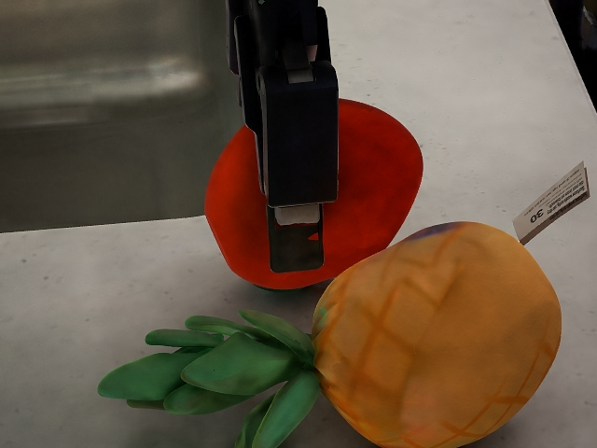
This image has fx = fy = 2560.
The distance from the camera to point x=252, y=149 comes out to 100 cm.
The picture puts point x=434, y=163 at a depth of 114 cm.
Measured from the camera, the orange toy pineapple at x=401, y=376 is 92 cm away.
The estimated depth of point x=170, y=320 from the camera is 104 cm.
In this image, the depth of point x=546, y=105 is roughly 118 cm.
The segment joining the orange toy pineapple at x=401, y=376 and point x=434, y=163 has a length of 23 cm.
Along the camera's viewing axis, point x=590, y=331 is 102 cm out.
The estimated depth of point x=227, y=377 from the camera is 93 cm.
